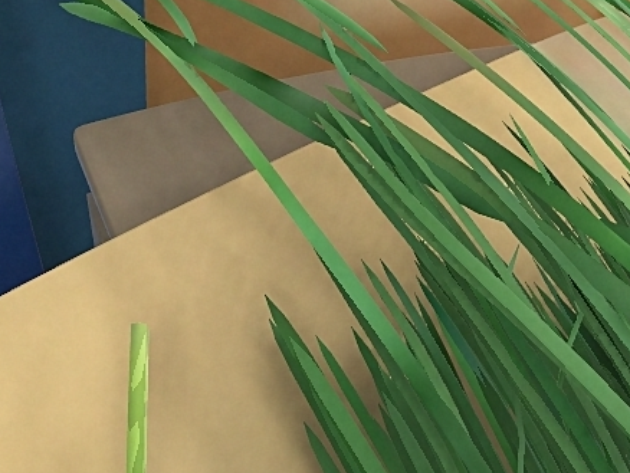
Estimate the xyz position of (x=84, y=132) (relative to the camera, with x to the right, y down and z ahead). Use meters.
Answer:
(-0.086, -0.041, 0.222)

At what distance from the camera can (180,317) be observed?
152 millimetres

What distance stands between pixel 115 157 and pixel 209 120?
0.135 ft

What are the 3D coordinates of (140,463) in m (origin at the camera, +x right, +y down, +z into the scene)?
(-0.030, 0.040, 0.101)

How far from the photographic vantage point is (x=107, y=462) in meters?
0.125

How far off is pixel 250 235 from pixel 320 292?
0.025 meters

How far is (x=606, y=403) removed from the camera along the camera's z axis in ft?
0.311

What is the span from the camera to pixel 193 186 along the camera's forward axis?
21.5 cm

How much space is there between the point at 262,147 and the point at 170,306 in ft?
0.321

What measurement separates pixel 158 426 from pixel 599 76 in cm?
25.7

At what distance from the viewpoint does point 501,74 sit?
0.834 ft

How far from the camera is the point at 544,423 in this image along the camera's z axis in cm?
9.9

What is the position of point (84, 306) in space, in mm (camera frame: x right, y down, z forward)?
(-58, 17, 148)

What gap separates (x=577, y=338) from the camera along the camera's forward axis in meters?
0.123

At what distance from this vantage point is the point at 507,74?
25.5 cm

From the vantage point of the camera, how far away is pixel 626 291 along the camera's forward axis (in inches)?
4.27
